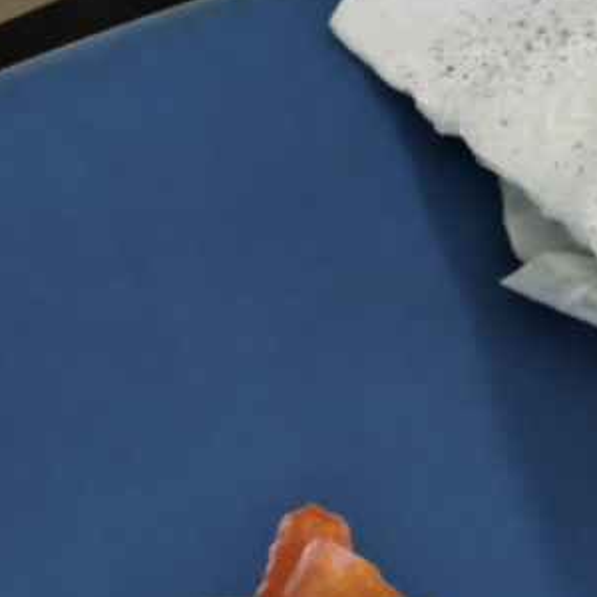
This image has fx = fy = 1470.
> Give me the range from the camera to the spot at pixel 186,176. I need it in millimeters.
274 mm
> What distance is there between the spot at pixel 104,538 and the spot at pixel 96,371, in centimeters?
3.1 cm
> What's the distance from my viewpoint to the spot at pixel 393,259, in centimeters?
26.6 cm
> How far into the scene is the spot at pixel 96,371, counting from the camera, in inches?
9.9 in
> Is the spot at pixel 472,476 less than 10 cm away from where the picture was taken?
No
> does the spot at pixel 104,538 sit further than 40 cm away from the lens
No
